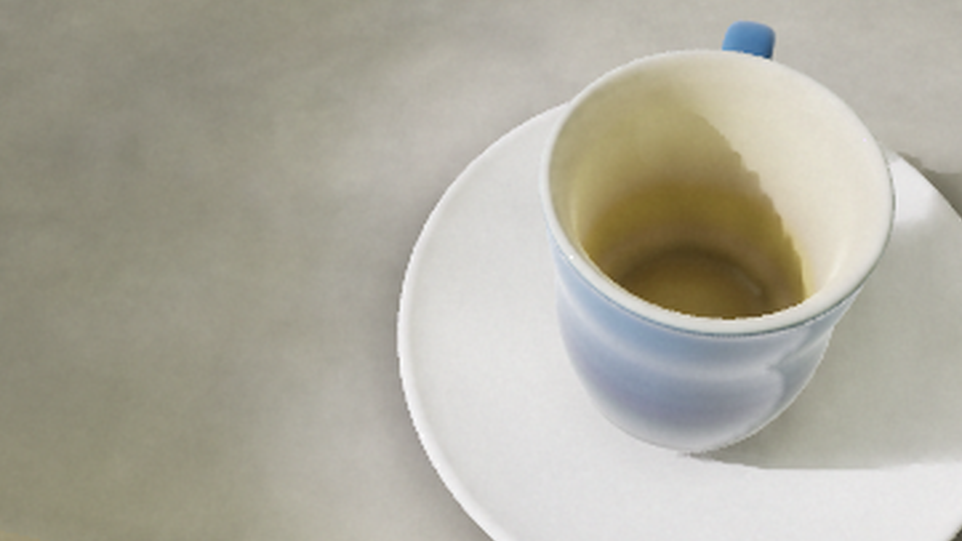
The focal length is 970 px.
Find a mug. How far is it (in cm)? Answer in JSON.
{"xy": [696, 310], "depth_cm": 22.4}
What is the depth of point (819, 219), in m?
0.196
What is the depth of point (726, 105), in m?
0.196
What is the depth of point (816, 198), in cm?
19.5
